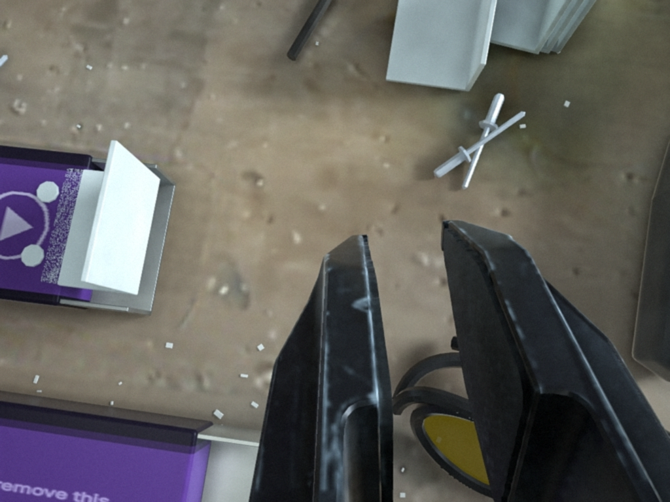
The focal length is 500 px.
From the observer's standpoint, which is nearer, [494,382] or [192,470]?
[494,382]

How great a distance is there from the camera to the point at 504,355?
6.1 cm

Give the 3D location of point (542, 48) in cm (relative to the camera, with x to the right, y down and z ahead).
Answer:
(8.3, -8.2, 20.2)

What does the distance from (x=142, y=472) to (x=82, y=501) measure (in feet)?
0.067

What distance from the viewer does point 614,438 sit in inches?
1.86

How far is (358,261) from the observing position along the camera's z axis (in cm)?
7.8

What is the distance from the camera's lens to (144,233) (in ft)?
0.562

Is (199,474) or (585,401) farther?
(199,474)

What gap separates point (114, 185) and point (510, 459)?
5.12 inches

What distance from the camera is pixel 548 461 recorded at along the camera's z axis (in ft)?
0.194

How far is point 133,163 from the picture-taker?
15.8cm

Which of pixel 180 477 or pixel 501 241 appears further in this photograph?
pixel 180 477

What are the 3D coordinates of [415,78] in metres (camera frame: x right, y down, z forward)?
(0.032, -0.070, 0.202)

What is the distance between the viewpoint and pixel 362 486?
62mm

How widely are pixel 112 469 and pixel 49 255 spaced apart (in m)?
0.075

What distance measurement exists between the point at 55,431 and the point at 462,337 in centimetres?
14.2

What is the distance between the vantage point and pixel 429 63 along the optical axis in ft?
0.661
